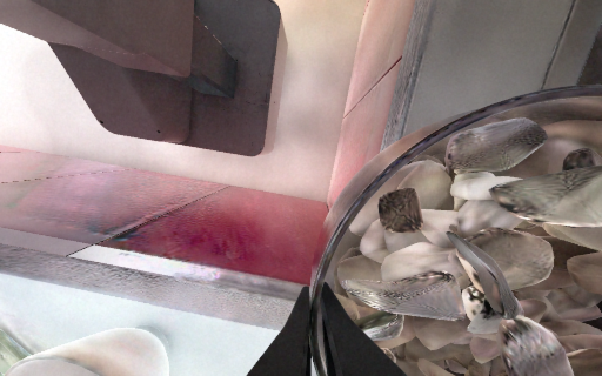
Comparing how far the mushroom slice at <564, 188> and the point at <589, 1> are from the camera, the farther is the point at <589, 1>.
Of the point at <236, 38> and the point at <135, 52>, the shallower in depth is the point at <135, 52>.
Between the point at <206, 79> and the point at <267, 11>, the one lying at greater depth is the point at <267, 11>.
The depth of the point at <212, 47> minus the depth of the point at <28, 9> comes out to 30.5 centimetres.
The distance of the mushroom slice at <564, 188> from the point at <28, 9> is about 43.6 centimetres.
